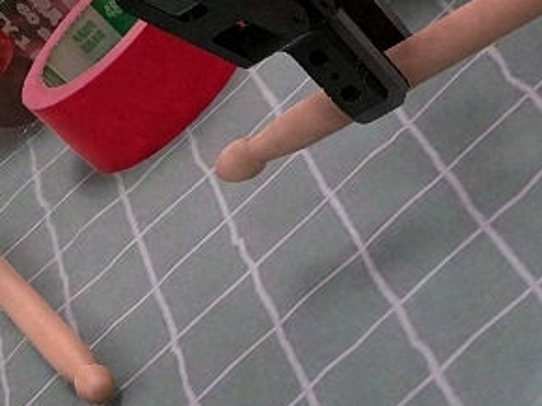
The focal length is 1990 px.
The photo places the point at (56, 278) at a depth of 85.2 centimeters.
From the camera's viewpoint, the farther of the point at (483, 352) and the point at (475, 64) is the point at (475, 64).
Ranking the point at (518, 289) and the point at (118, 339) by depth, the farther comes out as the point at (118, 339).
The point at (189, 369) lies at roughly 70.9 centimeters from the camera.
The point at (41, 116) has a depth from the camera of 88.2 centimeters.
